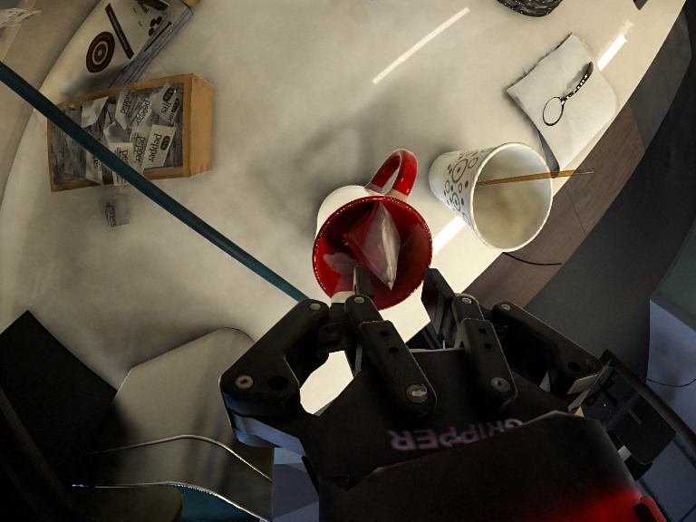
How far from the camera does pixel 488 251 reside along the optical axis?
0.357 metres

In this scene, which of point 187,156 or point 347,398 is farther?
point 187,156

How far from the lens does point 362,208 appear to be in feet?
1.009

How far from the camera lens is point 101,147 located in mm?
116

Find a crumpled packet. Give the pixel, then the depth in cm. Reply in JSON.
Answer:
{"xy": [371, 236], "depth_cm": 24.6}

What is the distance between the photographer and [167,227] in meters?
0.291

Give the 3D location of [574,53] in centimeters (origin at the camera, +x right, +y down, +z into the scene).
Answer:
(30.7, -28.1, 25.5)

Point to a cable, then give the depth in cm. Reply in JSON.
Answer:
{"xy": [140, 186], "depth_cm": 13.9}

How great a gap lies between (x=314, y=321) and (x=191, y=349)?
0.296 metres

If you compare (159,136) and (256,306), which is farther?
(256,306)

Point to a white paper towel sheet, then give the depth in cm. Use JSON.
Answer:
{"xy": [583, 111], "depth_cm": 28.8}

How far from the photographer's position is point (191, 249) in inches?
12.01

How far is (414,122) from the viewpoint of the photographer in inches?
11.28

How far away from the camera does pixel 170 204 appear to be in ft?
0.501

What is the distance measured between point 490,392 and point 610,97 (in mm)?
506

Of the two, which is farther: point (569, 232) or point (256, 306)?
point (569, 232)

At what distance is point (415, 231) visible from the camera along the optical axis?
235 mm

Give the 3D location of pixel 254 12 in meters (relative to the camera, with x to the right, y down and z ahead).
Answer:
(-0.095, -0.251, 0.219)

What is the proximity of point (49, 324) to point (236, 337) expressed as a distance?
1.163 feet

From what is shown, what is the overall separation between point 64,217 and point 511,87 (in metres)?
0.575
